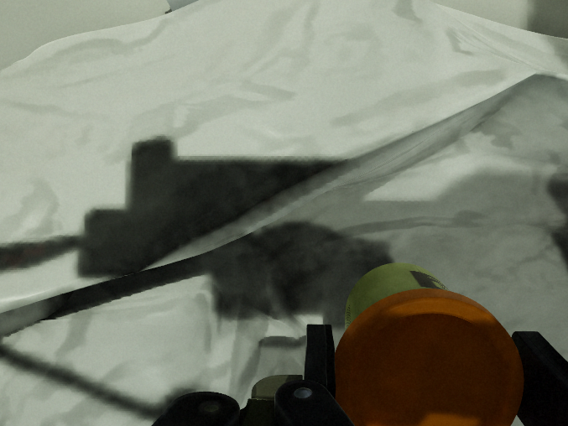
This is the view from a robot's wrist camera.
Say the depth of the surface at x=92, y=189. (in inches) Roughly 4.9in.
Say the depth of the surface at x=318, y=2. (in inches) Roughly 5.0in.
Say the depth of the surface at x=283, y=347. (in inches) Roughly 8.6in.
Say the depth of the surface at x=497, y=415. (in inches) Roughly 5.7in.
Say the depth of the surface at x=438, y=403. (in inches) Roughly 5.9in.
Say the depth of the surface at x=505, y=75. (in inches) Roughly 5.0in.
